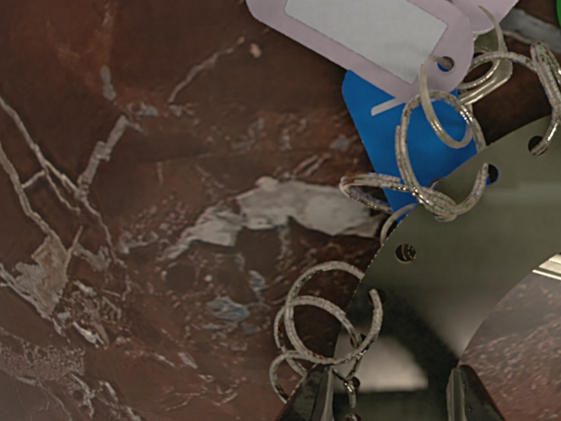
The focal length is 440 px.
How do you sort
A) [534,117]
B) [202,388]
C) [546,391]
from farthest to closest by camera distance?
[202,388] → [546,391] → [534,117]

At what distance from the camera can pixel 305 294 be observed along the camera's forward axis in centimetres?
10.7

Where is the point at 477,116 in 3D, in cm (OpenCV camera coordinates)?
(4.0, -1.9, 8.2)

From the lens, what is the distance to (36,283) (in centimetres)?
13.3

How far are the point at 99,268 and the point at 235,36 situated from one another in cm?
7.6

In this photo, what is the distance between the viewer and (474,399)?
0.073 m

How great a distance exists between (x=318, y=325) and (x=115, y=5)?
93mm

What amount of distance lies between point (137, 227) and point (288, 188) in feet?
0.142

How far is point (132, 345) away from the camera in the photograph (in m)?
0.130

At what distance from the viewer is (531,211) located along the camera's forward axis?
7.6 cm

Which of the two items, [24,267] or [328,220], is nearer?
[328,220]

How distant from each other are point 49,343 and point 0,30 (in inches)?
4.10

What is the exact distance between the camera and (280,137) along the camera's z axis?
9.4 cm

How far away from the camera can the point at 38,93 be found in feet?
0.352

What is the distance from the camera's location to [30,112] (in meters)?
0.110

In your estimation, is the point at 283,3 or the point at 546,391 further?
the point at 546,391

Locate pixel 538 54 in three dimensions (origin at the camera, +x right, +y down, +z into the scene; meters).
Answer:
(0.041, -0.025, 0.059)
